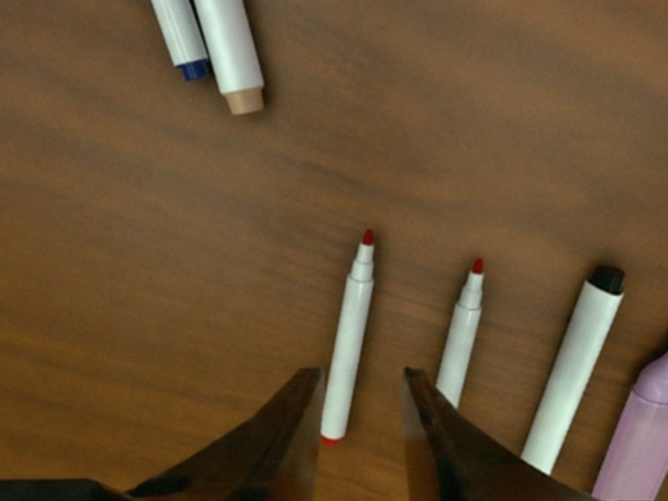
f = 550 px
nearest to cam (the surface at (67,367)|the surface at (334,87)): the surface at (334,87)
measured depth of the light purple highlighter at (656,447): 19 cm
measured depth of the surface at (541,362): 20 cm
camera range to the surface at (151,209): 19 cm
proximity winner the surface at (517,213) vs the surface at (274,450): the surface at (274,450)
